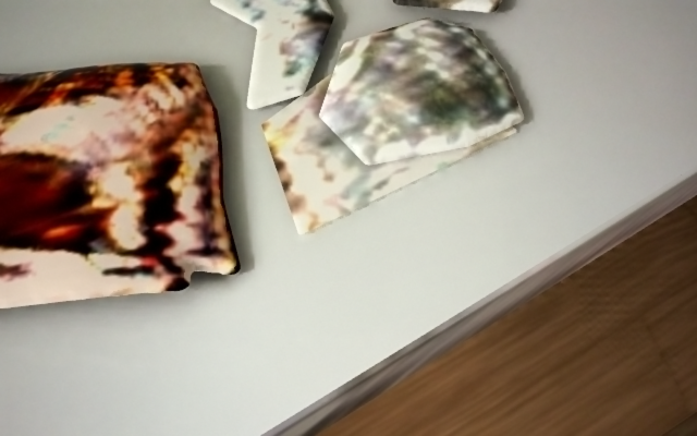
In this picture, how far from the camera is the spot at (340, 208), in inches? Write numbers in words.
fourteen inches
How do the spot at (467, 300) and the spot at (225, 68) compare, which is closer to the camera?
the spot at (467, 300)
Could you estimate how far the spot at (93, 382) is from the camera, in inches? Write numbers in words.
thirteen inches
